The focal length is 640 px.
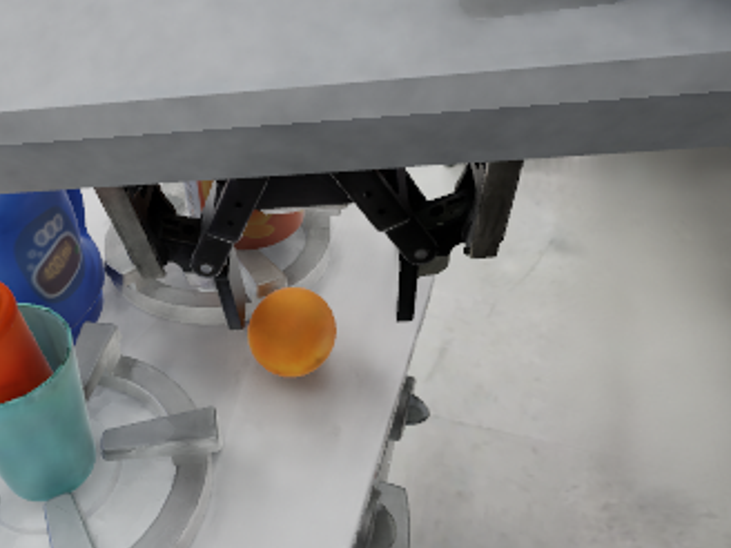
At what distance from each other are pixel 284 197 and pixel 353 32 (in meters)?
0.129

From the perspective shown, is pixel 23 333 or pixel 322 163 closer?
pixel 322 163

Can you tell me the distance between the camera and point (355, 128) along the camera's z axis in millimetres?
99

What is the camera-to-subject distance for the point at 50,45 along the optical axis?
3.81 inches

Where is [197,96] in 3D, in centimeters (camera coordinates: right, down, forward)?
(-2.5, -2.6, 9.4)

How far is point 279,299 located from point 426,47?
0.656ft

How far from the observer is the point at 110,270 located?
12.49 inches

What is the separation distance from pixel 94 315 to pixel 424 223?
0.176 meters

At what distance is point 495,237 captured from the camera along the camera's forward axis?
0.235 metres

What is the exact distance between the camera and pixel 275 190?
220mm

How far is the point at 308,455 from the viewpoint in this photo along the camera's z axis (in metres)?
0.270

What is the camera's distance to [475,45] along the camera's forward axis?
0.315 feet

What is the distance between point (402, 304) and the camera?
269 mm

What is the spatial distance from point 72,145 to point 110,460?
0.177 m

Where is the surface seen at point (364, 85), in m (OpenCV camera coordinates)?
(-0.001, -0.026, 0.094)

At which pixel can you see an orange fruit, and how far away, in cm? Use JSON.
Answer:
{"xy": [308, 328], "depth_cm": 27.9}

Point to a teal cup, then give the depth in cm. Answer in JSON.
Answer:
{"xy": [34, 444], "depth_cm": 19.9}

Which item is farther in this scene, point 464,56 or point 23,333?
point 23,333
